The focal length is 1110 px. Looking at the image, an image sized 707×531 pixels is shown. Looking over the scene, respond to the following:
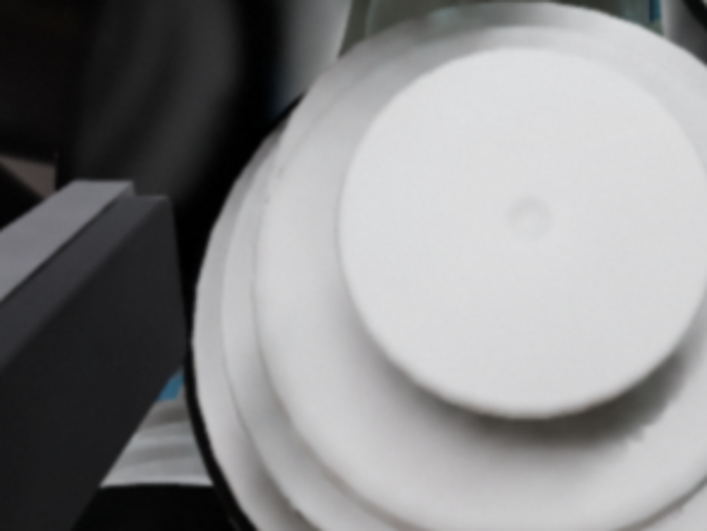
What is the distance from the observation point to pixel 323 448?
0.100m

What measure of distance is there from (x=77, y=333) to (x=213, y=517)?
9.3 cm

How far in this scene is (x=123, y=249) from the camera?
7.2 centimetres

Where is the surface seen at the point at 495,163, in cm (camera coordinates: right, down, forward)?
(1.2, -0.8, 9.0)

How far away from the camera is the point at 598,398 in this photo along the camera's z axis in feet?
0.276

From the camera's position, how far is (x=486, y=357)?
0.086 metres

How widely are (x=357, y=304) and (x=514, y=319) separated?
1.2cm

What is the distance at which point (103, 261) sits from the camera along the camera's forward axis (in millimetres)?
69

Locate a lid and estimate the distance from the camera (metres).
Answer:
[459,237], 0.088 metres

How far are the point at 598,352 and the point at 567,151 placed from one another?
0.017m

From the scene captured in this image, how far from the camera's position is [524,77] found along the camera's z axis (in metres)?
0.091

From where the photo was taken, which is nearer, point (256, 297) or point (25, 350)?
point (25, 350)

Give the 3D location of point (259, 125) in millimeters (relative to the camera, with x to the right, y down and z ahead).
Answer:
(-11, -17, 136)

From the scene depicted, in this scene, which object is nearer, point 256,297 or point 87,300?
point 87,300

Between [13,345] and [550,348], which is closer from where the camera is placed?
[13,345]

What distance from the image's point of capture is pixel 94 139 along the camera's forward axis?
10.7cm

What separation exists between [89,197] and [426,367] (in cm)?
2.7

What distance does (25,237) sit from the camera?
0.237ft
